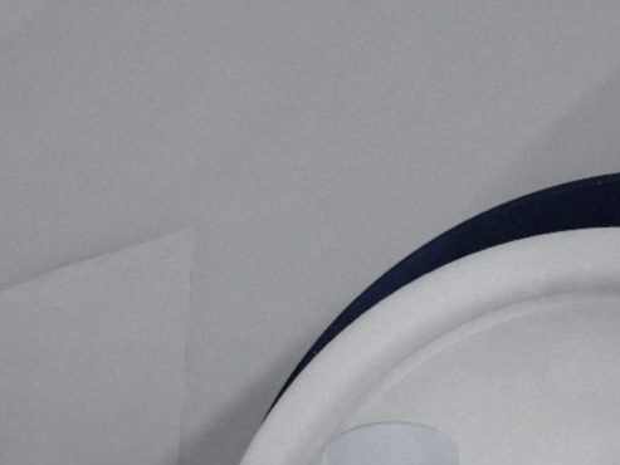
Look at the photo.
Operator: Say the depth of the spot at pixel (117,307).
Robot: about 41.7 centimeters
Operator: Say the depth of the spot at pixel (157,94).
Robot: about 44.7 centimeters
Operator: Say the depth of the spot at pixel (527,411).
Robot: about 27.9 centimeters
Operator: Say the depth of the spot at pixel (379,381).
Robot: about 25.8 centimeters
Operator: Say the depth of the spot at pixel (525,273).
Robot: about 23.9 centimeters
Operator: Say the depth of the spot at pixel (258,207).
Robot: about 41.3 centimeters
